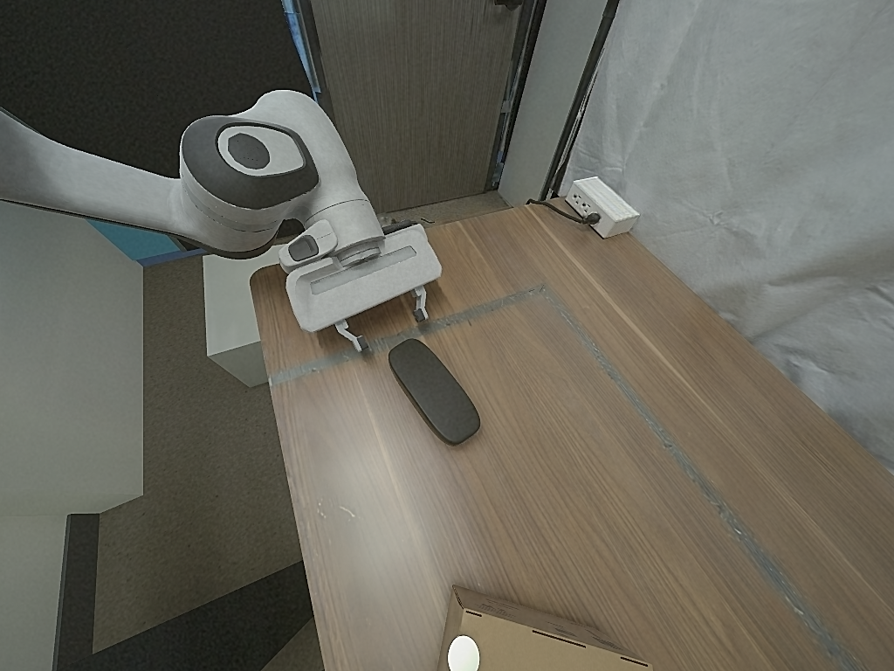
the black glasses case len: 15.9 centimetres
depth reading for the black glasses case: 37.2 centimetres
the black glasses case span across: 6.4 centimetres
